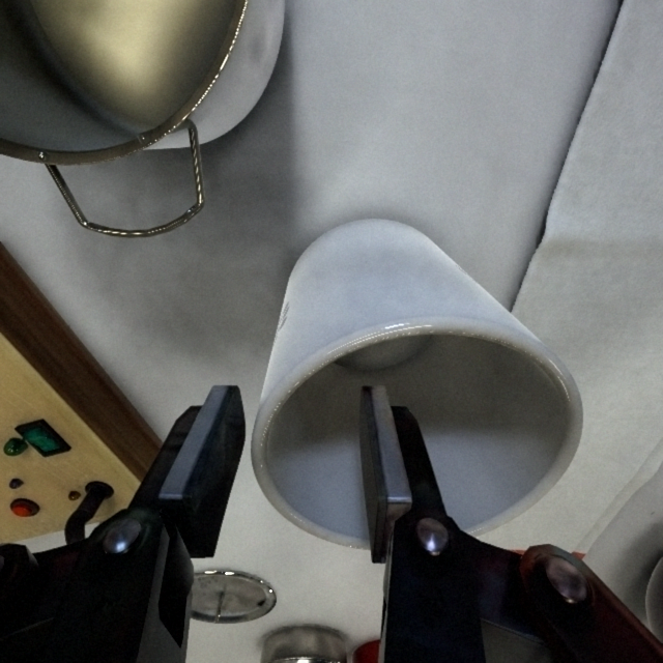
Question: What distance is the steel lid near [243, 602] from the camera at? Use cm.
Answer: About 31.3 centimeters.

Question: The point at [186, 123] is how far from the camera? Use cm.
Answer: About 8.0 centimeters.

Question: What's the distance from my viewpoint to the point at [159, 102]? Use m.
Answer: About 0.125 meters.

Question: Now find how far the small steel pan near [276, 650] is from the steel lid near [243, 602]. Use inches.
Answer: About 2.8 inches.

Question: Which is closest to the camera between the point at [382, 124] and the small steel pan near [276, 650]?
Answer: The point at [382, 124].

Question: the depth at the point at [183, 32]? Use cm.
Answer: About 11.6 centimeters.

